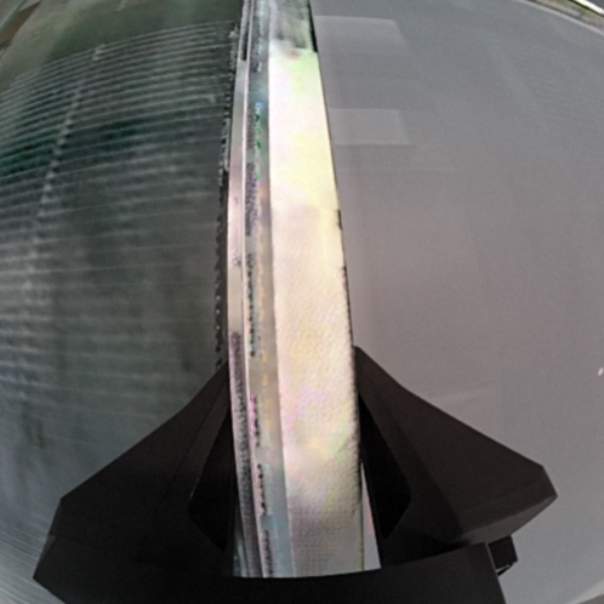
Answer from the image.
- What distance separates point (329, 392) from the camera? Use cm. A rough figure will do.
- 10 cm
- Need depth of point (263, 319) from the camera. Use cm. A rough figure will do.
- 11 cm
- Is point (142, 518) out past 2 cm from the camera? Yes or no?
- Yes
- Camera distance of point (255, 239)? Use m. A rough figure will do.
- 0.12 m
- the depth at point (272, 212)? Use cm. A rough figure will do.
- 11 cm
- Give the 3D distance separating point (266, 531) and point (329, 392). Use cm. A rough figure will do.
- 6 cm
